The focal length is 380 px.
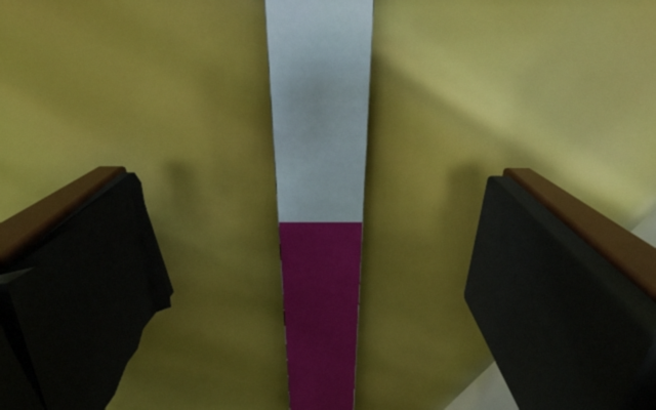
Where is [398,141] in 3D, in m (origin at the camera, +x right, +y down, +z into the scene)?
(0.015, -0.014, 0.084)

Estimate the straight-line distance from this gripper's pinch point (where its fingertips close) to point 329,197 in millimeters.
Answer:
20

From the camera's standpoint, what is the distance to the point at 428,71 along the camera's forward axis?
7.7 cm

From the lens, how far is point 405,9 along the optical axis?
7.2cm

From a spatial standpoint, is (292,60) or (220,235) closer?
(292,60)

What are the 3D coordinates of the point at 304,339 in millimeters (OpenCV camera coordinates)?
(-6, 37, 105)

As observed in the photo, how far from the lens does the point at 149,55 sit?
7.5 cm

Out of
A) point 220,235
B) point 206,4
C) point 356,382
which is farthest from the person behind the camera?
point 356,382

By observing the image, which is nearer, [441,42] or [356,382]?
[441,42]

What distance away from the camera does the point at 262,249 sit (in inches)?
3.76

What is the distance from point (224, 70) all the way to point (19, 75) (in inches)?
1.62

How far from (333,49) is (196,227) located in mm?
52

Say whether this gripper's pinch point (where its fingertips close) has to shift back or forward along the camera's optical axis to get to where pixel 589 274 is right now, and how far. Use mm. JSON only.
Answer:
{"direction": "back", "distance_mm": 29}

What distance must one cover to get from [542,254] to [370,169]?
0.045m

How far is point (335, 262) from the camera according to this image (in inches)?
3.69

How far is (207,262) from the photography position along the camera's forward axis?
9.7 cm

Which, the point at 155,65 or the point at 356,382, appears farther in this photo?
the point at 356,382

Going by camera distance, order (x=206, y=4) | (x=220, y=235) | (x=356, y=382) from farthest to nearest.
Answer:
(x=356, y=382), (x=220, y=235), (x=206, y=4)

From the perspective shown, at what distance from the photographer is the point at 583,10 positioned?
7.2 cm

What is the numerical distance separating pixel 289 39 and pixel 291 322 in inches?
2.72

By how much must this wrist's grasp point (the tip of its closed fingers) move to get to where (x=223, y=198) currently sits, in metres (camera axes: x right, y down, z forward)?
(-0.022, -0.008, 0.021)

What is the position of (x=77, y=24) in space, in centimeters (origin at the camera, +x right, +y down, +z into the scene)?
(-4.8, -3.4, 7.3)

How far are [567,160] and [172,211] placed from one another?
0.091 m

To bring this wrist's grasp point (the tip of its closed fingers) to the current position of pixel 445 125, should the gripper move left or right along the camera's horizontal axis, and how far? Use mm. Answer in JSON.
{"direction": "right", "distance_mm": 27}

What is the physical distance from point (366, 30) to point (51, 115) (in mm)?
67

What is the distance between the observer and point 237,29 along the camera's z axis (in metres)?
0.073

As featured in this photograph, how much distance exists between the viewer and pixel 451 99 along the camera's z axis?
0.080 metres
